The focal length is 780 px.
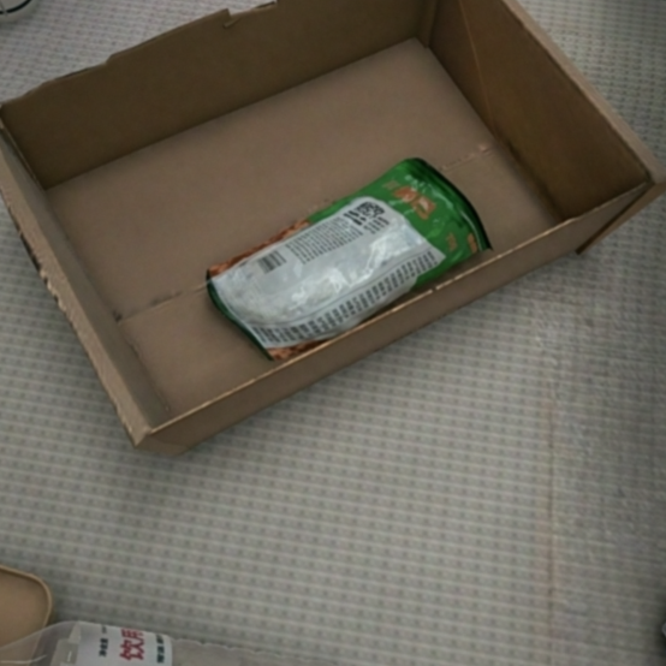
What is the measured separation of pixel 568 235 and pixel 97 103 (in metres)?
0.34

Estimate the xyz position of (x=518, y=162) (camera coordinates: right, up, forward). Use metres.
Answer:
(0.146, 0.134, 0.614)

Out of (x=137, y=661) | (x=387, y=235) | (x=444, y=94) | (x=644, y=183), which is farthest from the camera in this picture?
(x=444, y=94)

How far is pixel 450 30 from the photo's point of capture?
0.62 meters

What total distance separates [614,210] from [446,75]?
0.708 ft

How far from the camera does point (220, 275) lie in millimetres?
549

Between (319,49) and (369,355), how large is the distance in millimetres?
255

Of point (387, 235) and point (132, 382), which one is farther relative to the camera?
point (387, 235)

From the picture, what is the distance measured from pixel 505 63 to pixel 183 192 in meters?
0.26

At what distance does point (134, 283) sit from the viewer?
0.57 m

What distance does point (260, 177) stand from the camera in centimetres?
60.8

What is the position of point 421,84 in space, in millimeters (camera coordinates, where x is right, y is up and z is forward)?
(74, 208, 652)

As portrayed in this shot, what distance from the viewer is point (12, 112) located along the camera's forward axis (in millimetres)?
513

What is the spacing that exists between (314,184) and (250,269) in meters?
0.10

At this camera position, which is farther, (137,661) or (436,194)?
(436,194)

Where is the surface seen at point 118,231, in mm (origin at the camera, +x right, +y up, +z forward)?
(-161, 76, 584)

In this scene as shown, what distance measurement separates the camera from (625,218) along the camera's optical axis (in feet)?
1.75

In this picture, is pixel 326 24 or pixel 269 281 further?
pixel 326 24

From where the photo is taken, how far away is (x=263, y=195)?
1.973 ft

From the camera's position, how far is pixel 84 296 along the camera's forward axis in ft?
1.55

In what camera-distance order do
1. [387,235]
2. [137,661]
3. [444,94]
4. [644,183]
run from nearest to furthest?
1. [137,661]
2. [644,183]
3. [387,235]
4. [444,94]

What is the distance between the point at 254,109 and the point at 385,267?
0.20 meters

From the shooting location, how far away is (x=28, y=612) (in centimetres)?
43.4
